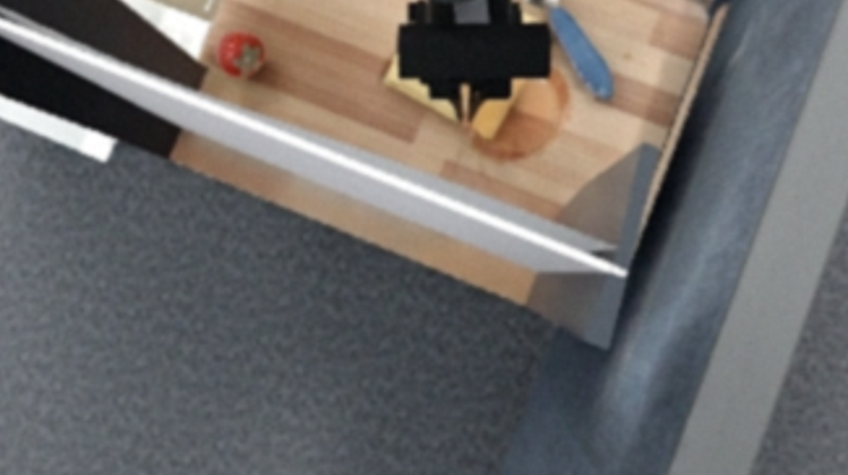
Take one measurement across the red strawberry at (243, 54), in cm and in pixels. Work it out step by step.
Physical size ~ 4.1 cm
Edges: (216, 54), (266, 54)
Size in the image = 266 - 216 = 50 px
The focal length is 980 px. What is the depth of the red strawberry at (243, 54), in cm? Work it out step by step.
Depth = focal length * physical size / size in the image = 980 * 4.1 / 50 = 80.4 cm
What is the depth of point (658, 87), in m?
0.82
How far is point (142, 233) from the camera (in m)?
1.45
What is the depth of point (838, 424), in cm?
134.2
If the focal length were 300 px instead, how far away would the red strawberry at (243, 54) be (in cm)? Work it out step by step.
Depth = focal length * physical size / size in the image = 300 * 4.1 / 50 = 24.6 cm
